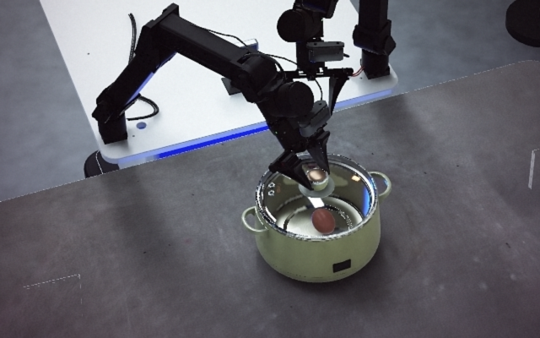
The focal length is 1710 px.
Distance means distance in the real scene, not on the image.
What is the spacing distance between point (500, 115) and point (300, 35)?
60.3cm

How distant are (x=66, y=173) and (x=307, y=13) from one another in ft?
5.069

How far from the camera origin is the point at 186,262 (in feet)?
11.226

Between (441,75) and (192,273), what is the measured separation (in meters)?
1.770

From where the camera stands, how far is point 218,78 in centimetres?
382.9

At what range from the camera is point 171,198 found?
355.4 centimetres

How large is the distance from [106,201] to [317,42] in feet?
1.882

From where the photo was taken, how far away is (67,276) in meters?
3.403

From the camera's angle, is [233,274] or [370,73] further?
[370,73]

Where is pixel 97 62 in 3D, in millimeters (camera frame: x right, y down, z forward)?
(-393, -243, 3883)

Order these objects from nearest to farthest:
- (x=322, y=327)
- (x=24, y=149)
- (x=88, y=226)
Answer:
(x=322, y=327) → (x=88, y=226) → (x=24, y=149)

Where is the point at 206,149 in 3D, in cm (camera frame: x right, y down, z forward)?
(-13.7, -4.3, 366.0)

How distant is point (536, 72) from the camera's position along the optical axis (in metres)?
3.809

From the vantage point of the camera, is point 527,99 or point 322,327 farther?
point 527,99

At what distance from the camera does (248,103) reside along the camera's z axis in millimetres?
3764

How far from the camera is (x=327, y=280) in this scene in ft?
10.954

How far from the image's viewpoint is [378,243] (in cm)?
339.2
